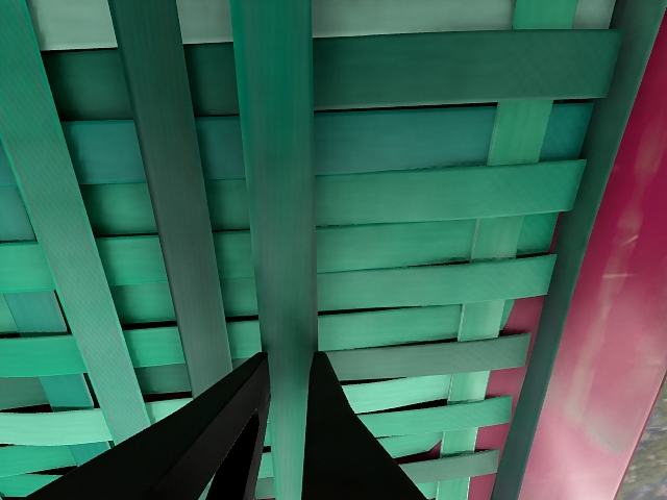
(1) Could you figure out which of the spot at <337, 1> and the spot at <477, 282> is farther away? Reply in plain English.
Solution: The spot at <477, 282> is further.
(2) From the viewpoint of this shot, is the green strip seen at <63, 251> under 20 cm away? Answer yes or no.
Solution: yes
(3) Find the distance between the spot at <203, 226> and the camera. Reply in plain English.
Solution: About 8.5 cm.
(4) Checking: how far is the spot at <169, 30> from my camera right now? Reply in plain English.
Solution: About 6.9 cm.
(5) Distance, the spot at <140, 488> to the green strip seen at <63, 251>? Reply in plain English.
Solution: I get 8.2 cm.
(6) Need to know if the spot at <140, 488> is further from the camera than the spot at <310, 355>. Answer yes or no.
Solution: no
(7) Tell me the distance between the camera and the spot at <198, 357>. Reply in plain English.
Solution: Maybe 10.1 cm.
